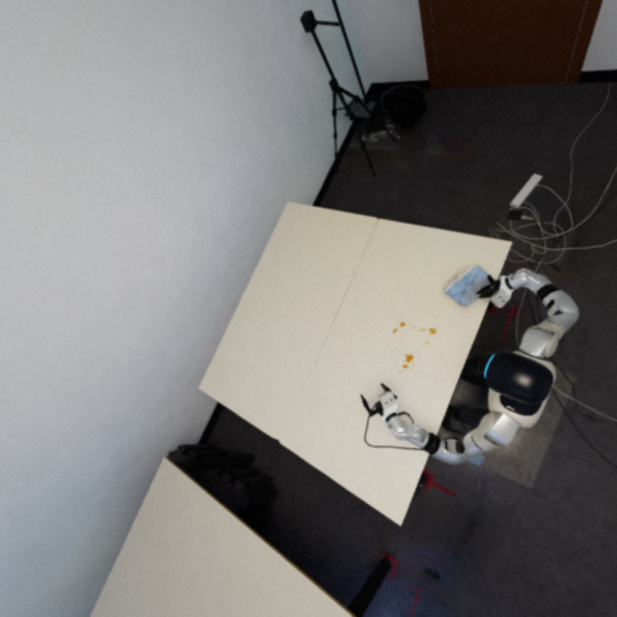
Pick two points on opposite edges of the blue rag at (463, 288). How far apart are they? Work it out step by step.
True size ≈ 17.2 cm
Opposite edges: (453, 299), (482, 269)
Size in the image = √((482 - 453)² + (299 - 269)²) = 42 px
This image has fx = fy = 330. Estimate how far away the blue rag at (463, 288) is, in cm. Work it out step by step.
Distance from the camera = focal length · true size / size in the image = 330 · 17.2 / 42 = 135.1 cm
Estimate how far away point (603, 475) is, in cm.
157.8
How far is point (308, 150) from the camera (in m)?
2.537
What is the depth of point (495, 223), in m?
2.173
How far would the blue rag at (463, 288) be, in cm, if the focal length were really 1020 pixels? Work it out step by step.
Distance from the camera = focal length · true size / size in the image = 1020 · 17.2 / 42 = 417.7 cm
